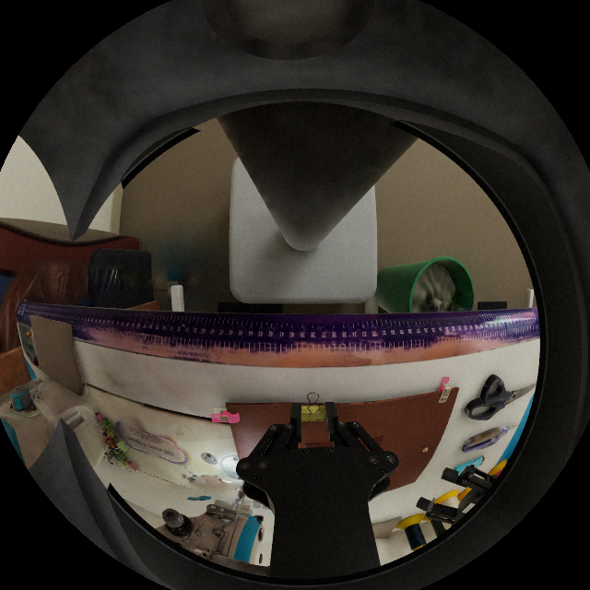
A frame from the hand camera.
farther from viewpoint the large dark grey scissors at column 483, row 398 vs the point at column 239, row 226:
point at column 239, row 226
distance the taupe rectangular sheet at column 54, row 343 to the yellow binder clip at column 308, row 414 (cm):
41.4
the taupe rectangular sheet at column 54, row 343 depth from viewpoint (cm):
20.2
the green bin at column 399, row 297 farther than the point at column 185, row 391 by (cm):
40.8
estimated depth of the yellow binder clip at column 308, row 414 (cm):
15.8
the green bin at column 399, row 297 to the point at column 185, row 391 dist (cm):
60.5
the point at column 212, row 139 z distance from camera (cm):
85.3
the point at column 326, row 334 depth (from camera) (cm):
20.4
